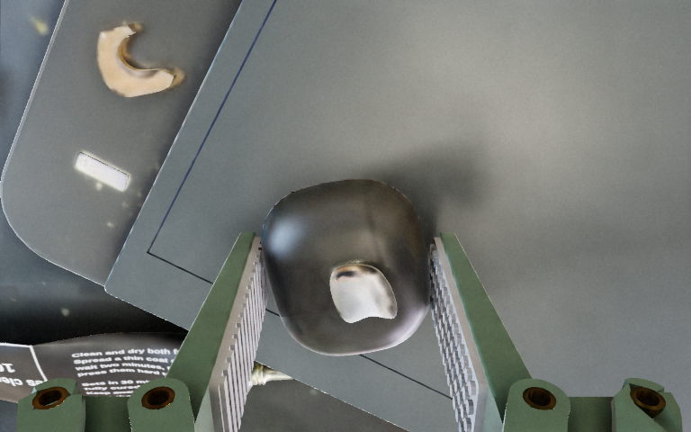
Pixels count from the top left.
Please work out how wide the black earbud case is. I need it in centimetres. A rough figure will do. 5 cm
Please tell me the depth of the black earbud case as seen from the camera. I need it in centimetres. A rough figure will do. 16 cm
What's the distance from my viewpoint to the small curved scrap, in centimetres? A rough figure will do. 19 cm
